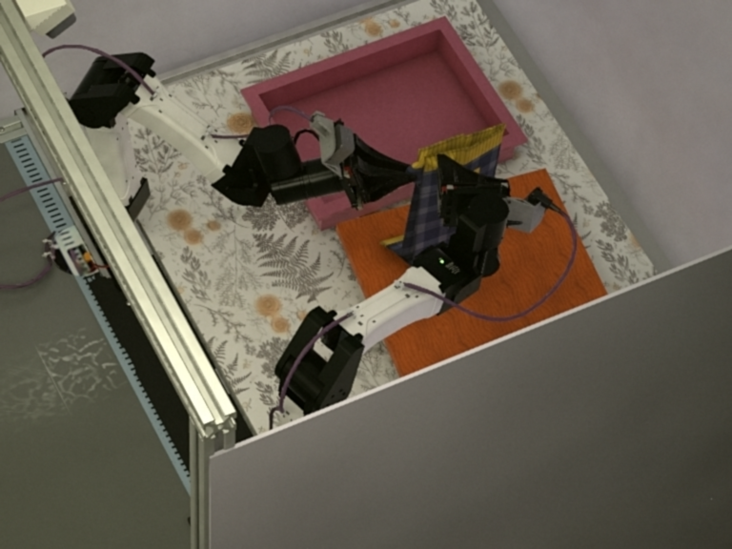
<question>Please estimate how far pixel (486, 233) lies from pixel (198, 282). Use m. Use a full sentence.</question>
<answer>In the real scene, pixel (486, 233) and pixel (198, 282) are separated by 0.6 m, point to point.</answer>
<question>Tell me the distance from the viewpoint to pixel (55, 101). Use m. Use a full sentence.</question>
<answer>From the lens, pixel (55, 101) is about 3.3 m away.</answer>
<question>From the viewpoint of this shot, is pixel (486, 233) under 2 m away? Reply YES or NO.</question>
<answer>NO</answer>
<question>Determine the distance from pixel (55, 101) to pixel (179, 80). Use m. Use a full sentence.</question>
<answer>In the real scene, pixel (55, 101) and pixel (179, 80) are separated by 1.3 m, point to point.</answer>
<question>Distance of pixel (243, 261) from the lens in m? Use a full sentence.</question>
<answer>Pixel (243, 261) appears at a camera distance of 4.4 m.</answer>
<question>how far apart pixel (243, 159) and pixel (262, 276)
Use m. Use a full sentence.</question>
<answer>Measured point to point, pixel (243, 159) and pixel (262, 276) are 0.3 m apart.</answer>
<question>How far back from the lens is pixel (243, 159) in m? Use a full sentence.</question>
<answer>The distance between the lens and pixel (243, 159) is 4.1 m.</answer>
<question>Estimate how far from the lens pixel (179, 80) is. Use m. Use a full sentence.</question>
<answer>Relative to the camera, pixel (179, 80) sits at a depth of 4.6 m.</answer>
